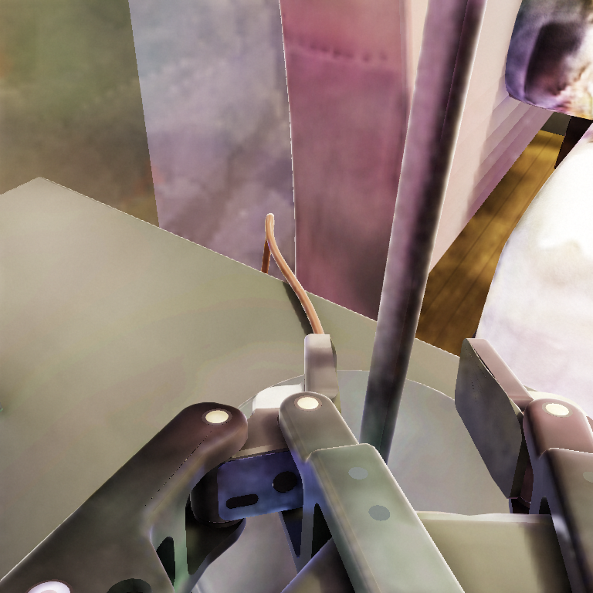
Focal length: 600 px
measured depth of point (493, 149) (centimeters): 64.5
measured depth of the lamp cord near (315, 320) (centimeters): 29.8
measured depth of point (66, 383) (centimeters): 26.9
measured depth of point (100, 253) (centimeters): 34.7
